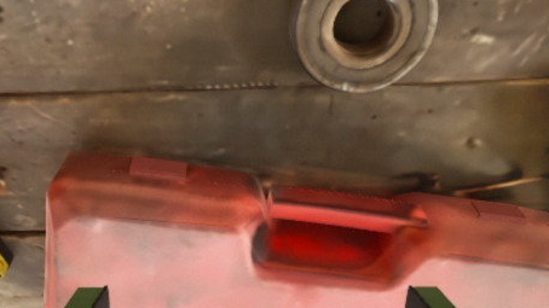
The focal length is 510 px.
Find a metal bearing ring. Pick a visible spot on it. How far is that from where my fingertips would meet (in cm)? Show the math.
Where the fingertips would meet: pixel (255, 302), depth: about 16.4 cm
Metal bearing ring: pixel (405, 33), depth: about 39.0 cm
Ahead = object depth - fingertip depth = 39.0 - 16.4 = 22.6 cm
Right of the fingertips: about 12.3 cm
Down from the fingertips: about -14.3 cm
Total distance = sqrt(ahead^2 + right^2 + down^2) = sqrt(22.6^2 + 12.3^2 + (-14.3)^2) = 29.4 cm
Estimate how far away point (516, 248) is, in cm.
44.9
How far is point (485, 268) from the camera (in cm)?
44.0
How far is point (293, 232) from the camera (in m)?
0.463
